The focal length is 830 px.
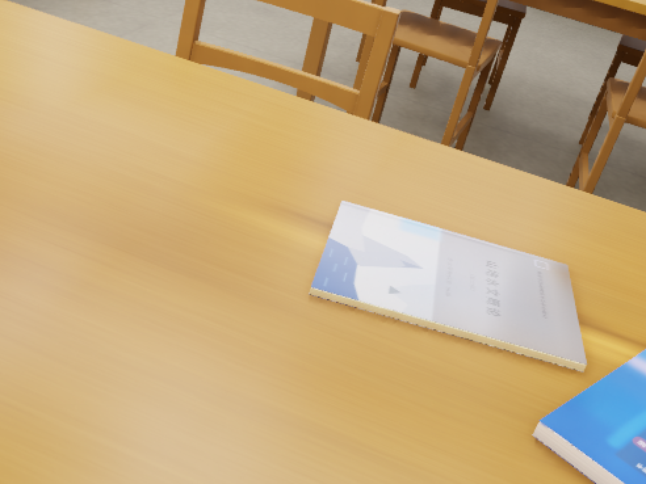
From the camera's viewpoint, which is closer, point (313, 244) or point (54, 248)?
point (54, 248)

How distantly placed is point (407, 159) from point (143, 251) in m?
0.45

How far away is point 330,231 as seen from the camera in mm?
895

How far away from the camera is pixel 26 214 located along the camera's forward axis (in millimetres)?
787

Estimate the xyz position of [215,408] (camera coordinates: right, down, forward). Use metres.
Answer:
(-0.081, 0.126, 0.622)

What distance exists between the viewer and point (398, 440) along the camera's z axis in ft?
2.10

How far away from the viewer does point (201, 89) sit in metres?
1.16

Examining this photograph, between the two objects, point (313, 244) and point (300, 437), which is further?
point (313, 244)

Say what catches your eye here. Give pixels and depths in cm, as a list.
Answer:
- wooden chair (364, 17): 139.7 cm

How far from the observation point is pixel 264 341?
0.70 m

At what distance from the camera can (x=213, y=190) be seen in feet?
3.00

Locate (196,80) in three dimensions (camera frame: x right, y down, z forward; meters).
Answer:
(-0.182, -0.232, 1.182)

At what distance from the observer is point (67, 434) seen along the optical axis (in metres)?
0.56

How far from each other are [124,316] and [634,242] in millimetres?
668

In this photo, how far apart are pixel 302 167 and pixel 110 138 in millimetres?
232

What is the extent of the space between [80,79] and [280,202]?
36.6cm

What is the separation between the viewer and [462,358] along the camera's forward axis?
29.58 inches
